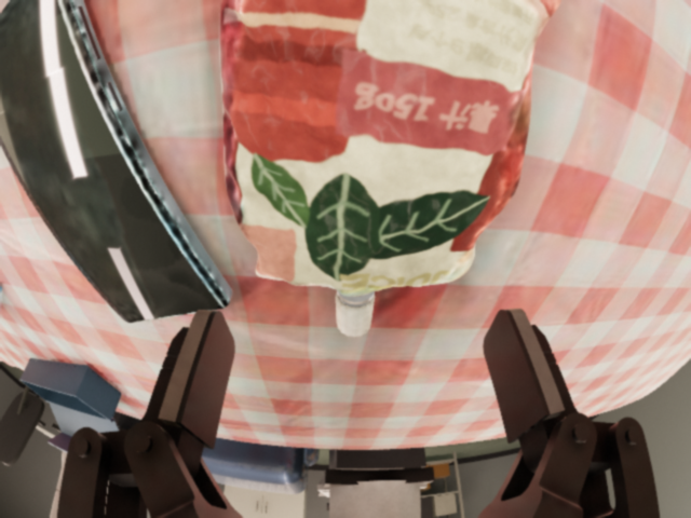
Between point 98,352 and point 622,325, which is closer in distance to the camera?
point 622,325

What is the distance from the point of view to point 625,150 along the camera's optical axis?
0.081 metres

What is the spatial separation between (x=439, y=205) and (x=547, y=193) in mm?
56

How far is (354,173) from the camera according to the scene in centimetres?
7.3

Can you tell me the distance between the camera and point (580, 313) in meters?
0.145

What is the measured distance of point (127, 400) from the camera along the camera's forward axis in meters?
0.248

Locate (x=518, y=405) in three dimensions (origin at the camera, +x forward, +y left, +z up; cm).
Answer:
(6.9, -4.8, -4.0)

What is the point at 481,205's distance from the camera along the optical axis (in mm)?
83

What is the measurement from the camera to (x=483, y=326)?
0.148 meters

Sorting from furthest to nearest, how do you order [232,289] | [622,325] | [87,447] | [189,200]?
[622,325]
[232,289]
[189,200]
[87,447]

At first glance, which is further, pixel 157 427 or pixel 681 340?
pixel 681 340

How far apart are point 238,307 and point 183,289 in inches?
1.15

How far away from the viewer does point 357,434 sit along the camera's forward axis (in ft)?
0.842

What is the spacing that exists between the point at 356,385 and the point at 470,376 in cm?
7.6

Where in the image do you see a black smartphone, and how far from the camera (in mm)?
(48, 124), 65 mm

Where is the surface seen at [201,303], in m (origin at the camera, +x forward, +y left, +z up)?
(0.122, 0.062, -0.019)

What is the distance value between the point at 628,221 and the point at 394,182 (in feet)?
0.418

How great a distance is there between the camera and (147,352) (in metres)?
0.172

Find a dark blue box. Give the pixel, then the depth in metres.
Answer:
(71, 393), 0.174 metres
